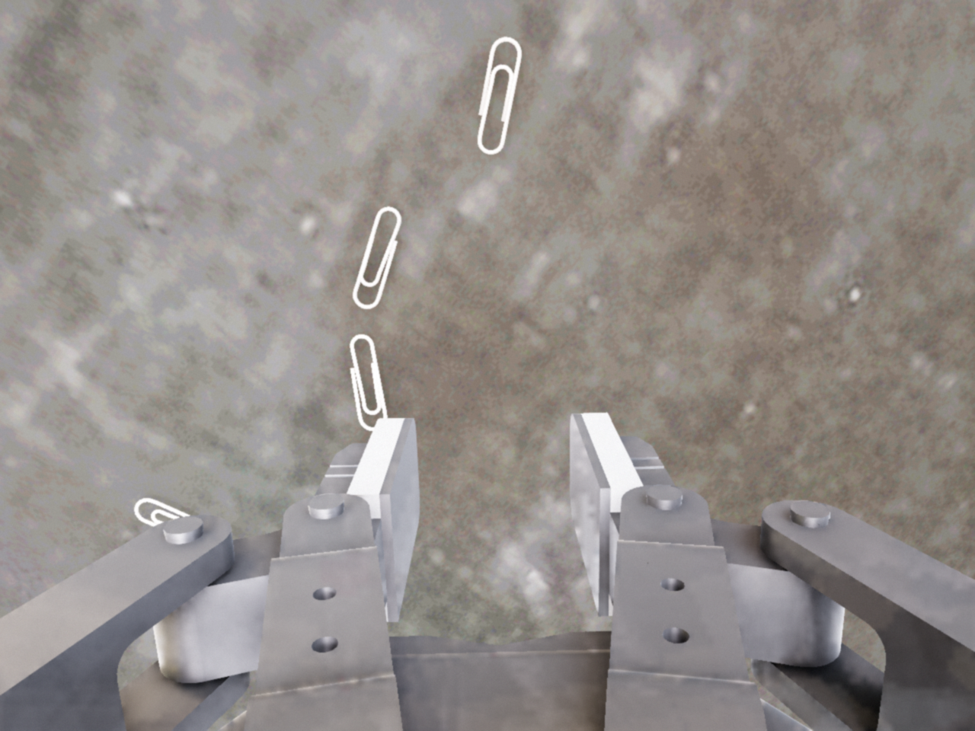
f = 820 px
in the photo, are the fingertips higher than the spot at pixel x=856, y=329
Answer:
no
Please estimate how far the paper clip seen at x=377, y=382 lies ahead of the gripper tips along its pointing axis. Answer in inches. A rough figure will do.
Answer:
3
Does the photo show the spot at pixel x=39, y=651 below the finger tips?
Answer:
yes
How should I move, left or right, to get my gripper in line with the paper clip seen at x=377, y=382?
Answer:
left
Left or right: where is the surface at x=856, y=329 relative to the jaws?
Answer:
right
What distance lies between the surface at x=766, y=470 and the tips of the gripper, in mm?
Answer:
121
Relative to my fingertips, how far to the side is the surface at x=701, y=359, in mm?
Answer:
60 right
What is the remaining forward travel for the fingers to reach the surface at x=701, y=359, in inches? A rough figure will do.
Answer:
3
